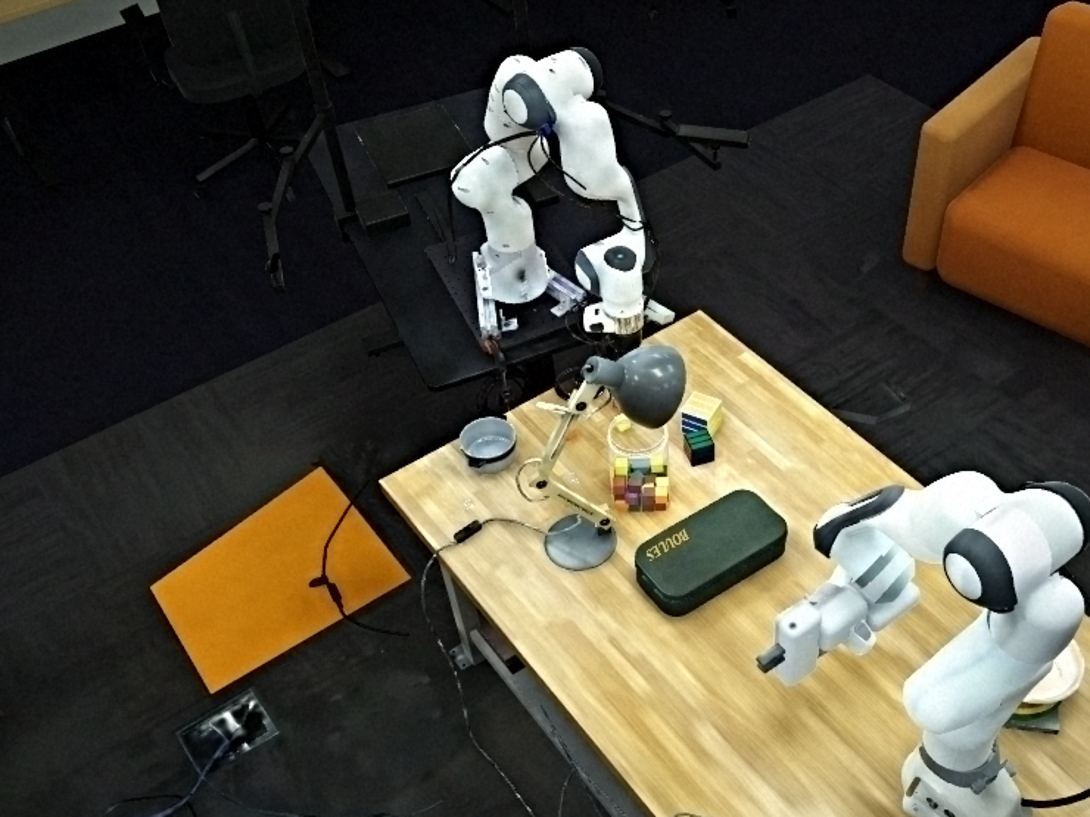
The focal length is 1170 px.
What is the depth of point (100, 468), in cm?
366.6
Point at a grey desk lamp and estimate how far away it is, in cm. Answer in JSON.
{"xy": [659, 386], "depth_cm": 206.8}
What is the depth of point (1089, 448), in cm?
355.1
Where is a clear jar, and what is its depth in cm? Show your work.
Position in the image: (645, 483)
Edges: (608, 464), (668, 461)
Size in pixels = √((668 − 608)² + (464 − 461)²) = 60 px
Actual size ≈ 12.2 cm
Distance = focal length × actual size ÷ size in pixels = 1170 × 12.2 ÷ 60 = 237.9 cm
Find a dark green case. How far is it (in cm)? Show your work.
Position in the image: (678, 561)
Edges: (643, 591), (776, 511)
Size in pixels = √((776 − 643)² + (591 − 511)²) = 155 px
Actual size ≈ 31.5 cm
Distance = focal length × actual size ÷ size in pixels = 1170 × 31.5 ÷ 155 = 237.8 cm
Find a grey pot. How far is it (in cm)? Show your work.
Position in the image: (498, 442)
Edges: (462, 454), (516, 436)
Size in pixels = √((516 − 462)² + (454 − 436)²) = 57 px
Actual size ≈ 13.3 cm
Distance = focal length × actual size ÷ size in pixels = 1170 × 13.3 ÷ 57 = 273.0 cm
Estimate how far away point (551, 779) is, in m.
2.888
